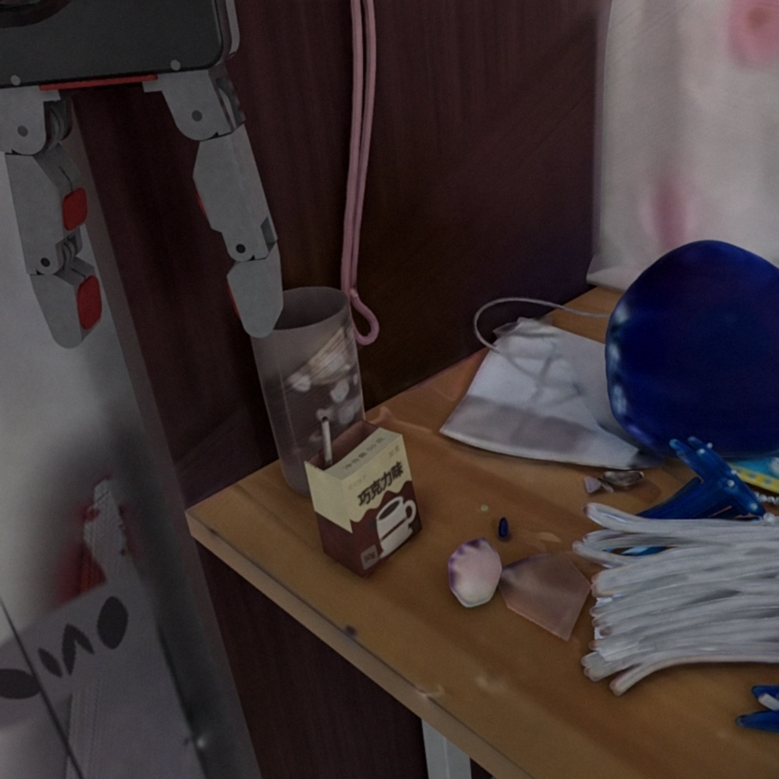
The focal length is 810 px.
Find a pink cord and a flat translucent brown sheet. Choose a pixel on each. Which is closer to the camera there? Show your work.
Pink cord: at (357, 170), depth ≈ 66.6 cm
Flat translucent brown sheet: at (554, 581), depth ≈ 54.7 cm
Comparison: 54.7 < 66.6
Closer: flat translucent brown sheet
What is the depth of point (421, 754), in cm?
105.1
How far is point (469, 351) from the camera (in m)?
0.872
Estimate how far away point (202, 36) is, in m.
0.423
